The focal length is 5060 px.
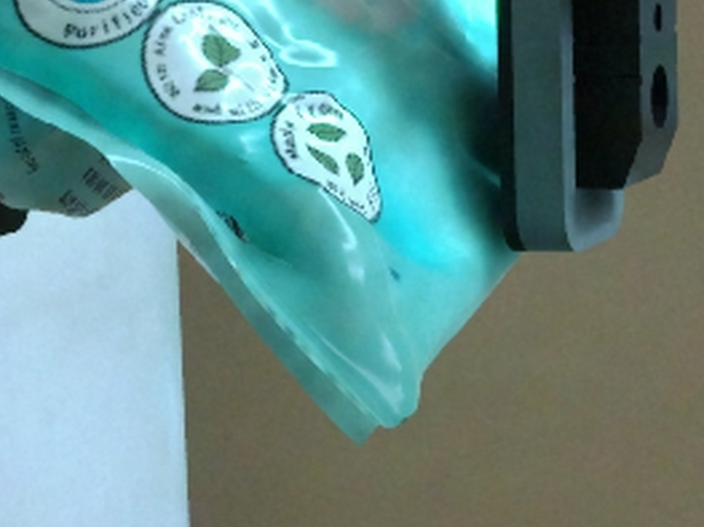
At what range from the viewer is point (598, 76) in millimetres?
502

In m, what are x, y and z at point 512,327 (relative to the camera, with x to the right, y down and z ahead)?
(0.052, 0.021, 1.646)

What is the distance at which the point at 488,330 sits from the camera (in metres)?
1.649

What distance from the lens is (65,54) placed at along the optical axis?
0.485 meters

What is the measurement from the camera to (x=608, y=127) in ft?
1.649

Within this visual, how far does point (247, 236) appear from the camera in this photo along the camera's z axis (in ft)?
1.576

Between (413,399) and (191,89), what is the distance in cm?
3.8

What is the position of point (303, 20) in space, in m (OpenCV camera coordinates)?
(-0.005, -0.024, 0.493)

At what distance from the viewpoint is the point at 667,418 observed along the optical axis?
5.359 feet

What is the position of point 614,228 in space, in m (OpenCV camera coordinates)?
(0.027, -0.004, 0.518)

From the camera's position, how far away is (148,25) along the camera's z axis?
484 mm

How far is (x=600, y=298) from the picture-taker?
1633 mm

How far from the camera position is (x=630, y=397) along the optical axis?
163.6 centimetres
